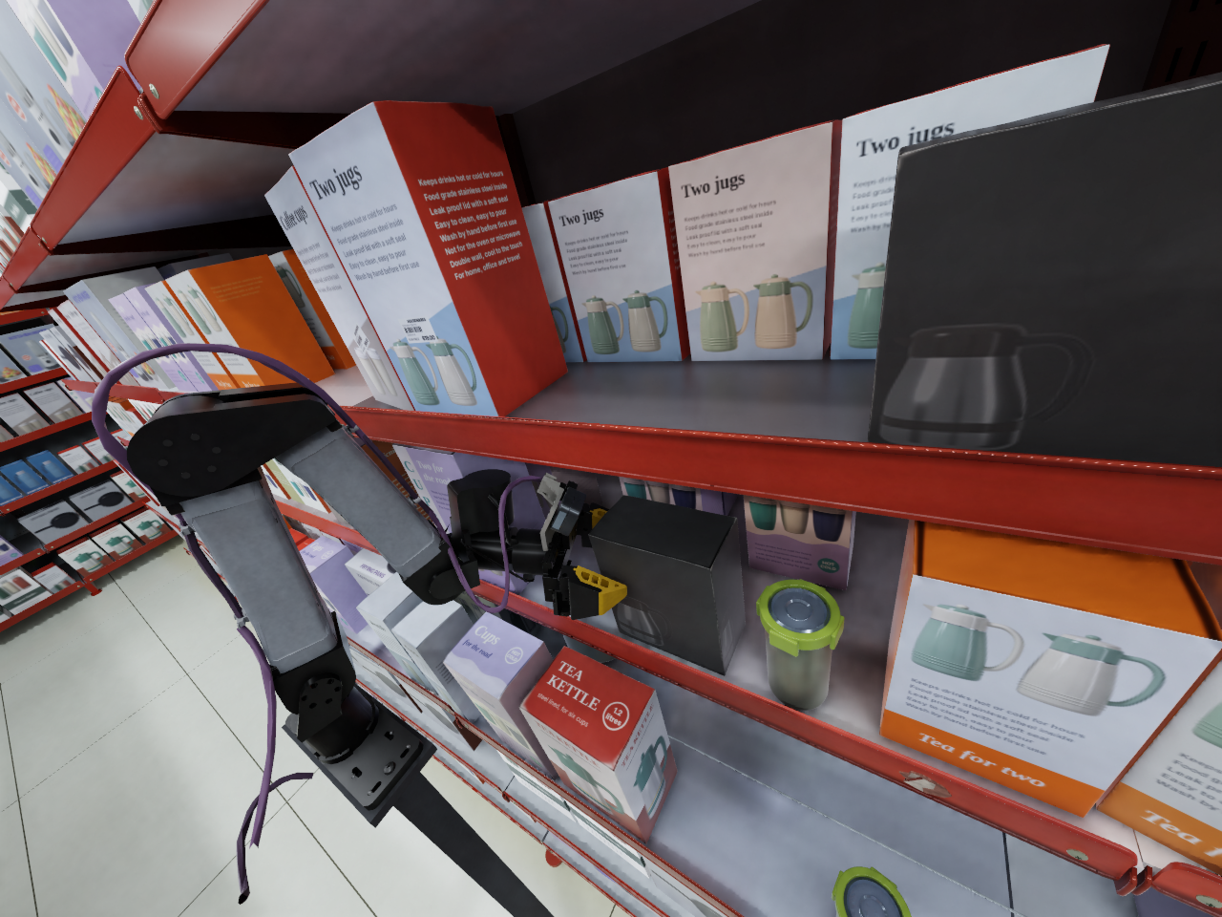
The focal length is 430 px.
Which one is more distant from the lens: the black box at pixel 693,609 or the jug box at pixel 456,245?
Answer: the black box
How broad is the green rimmed container at pixel 780,607?
Answer: approx. 7.3 cm
Length of the green rimmed container at pixel 780,607?
Answer: approx. 13.4 cm
